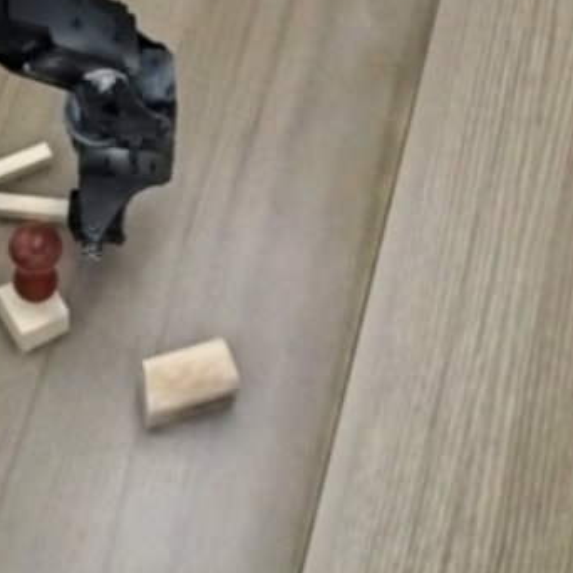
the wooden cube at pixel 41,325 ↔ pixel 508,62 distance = 28.5cm
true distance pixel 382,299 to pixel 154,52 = 16.4cm
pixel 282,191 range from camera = 94.6cm
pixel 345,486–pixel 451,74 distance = 23.3cm
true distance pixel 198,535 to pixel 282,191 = 21.4cm
